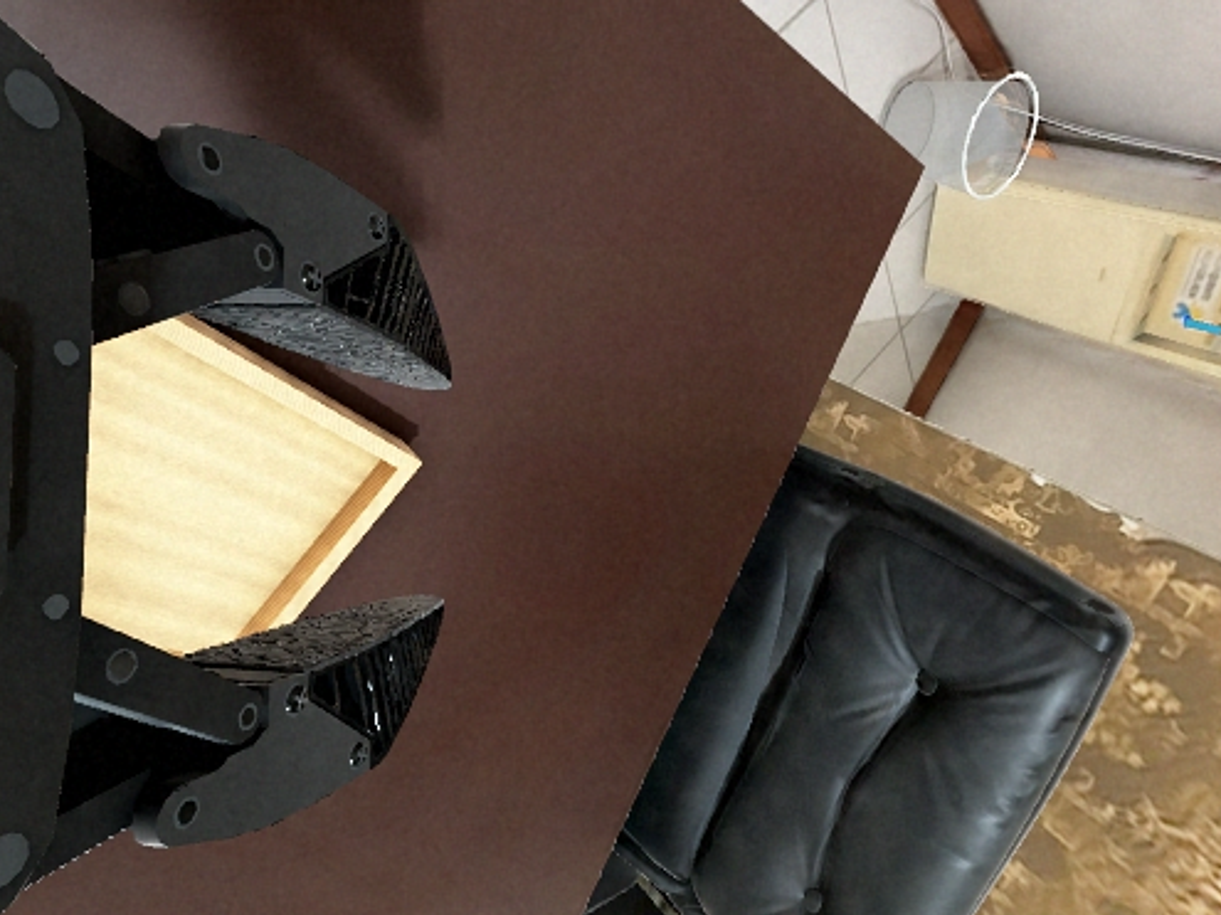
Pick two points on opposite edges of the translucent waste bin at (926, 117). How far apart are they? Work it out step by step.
Physical size ≈ 22.3 cm
Edge pixels: (958, 81), (966, 192)
Size in the image = sqrt((966 - 958)^2 + (192 - 81)^2) = 111 px
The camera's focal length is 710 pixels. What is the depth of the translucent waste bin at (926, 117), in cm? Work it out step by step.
Distance from the camera = focal length * physical size / size in the image = 710 * 22.3 / 111 = 142.6 cm
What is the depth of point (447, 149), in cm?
30.9
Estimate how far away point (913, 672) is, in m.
0.585
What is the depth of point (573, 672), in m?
0.537
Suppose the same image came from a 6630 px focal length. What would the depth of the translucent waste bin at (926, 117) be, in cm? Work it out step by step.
Distance from the camera = focal length * physical size / size in the image = 6630 * 22.3 / 111 = 1332.0 cm
